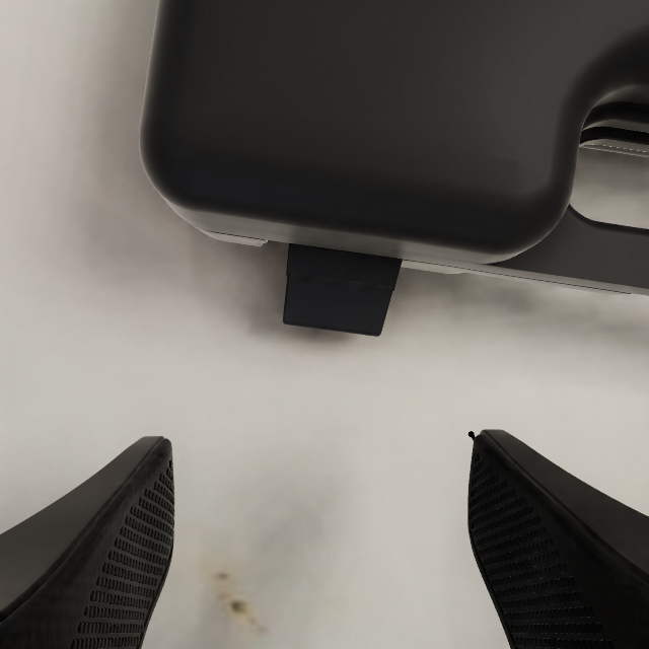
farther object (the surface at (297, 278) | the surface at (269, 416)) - The surface at (269, 416)
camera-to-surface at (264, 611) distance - 16.6 centimeters
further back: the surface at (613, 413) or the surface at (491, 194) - The surface at (613, 413)
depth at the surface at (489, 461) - 10.9 centimeters
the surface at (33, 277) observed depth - 16.7 centimeters
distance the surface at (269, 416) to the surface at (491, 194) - 8.7 centimeters
